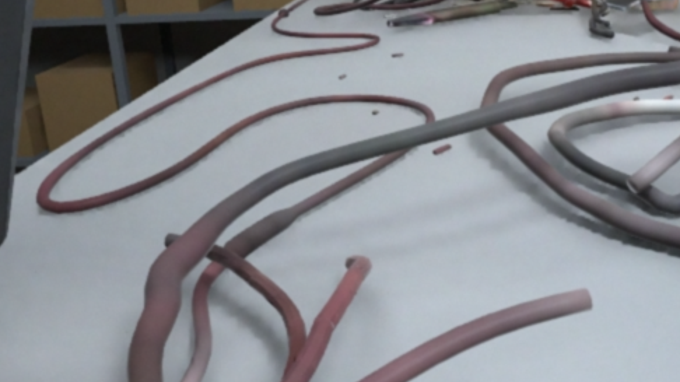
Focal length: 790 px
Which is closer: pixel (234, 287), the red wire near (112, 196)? Checking pixel (234, 287) against the red wire near (112, 196), the one with less depth is pixel (234, 287).
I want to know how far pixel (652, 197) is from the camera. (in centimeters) The camera sees pixel (652, 197) at a depth of 19.3 cm.
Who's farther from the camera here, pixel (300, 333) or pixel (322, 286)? Between pixel (300, 333) and pixel (322, 286), the more distant from the lens is pixel (322, 286).
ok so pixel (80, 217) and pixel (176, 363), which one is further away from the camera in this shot Between pixel (176, 363) and pixel (80, 217), the one that lies farther from the camera is pixel (80, 217).
